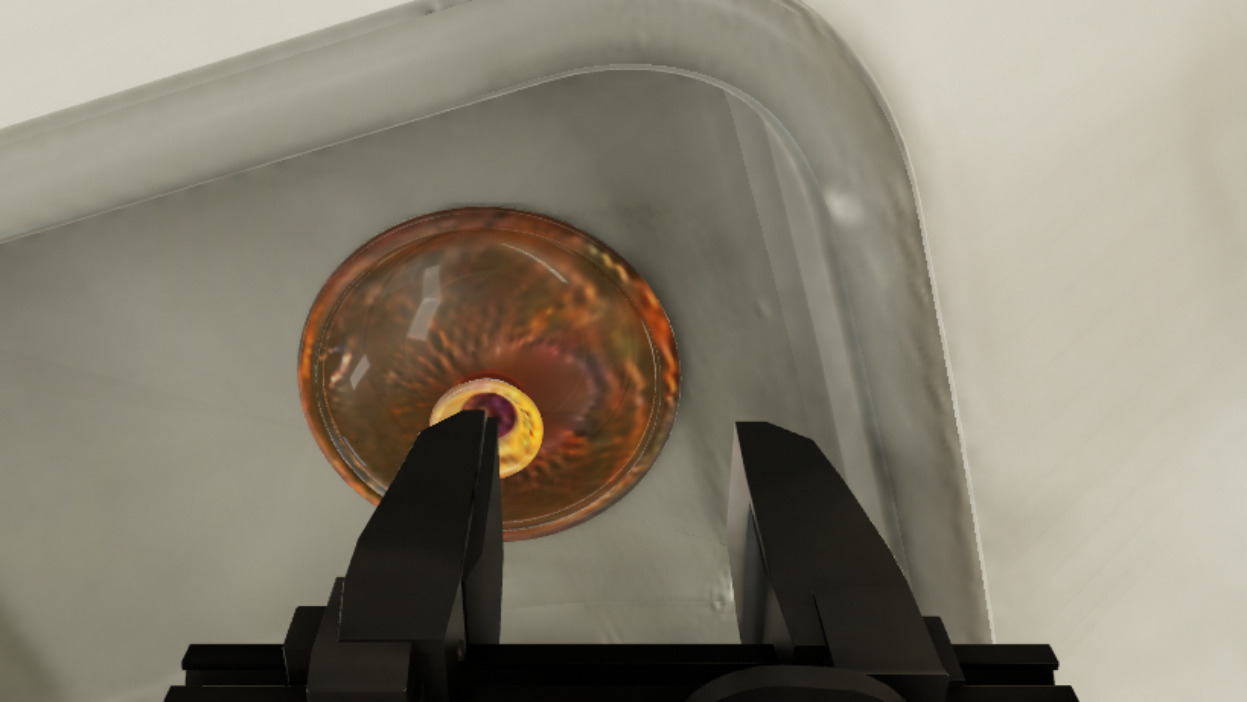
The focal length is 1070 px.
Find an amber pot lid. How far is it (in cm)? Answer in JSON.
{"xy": [399, 344], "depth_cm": 21.9}
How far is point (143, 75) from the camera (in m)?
0.14
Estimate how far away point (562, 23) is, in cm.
13.1
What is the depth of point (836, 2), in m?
0.14
